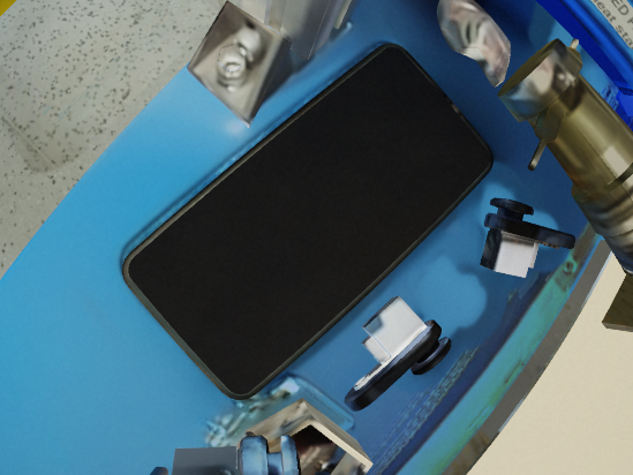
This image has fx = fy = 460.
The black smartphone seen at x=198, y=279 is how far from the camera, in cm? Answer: The black smartphone seen at x=198, y=279 sits 18.2 cm from the camera.
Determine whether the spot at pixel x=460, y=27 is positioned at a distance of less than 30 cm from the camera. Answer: Yes.
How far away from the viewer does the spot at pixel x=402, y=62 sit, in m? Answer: The estimated depth of the spot at pixel x=402, y=62 from the camera is 0.202 m.
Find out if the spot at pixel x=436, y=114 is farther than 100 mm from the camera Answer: Yes.
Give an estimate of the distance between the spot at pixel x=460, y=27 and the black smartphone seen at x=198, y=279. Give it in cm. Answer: The black smartphone seen at x=198, y=279 lies at a distance from the spot at pixel x=460, y=27 of about 14.8 cm.
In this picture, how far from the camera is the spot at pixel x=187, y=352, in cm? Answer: The camera sees the spot at pixel x=187, y=352 at a depth of 18.0 cm.
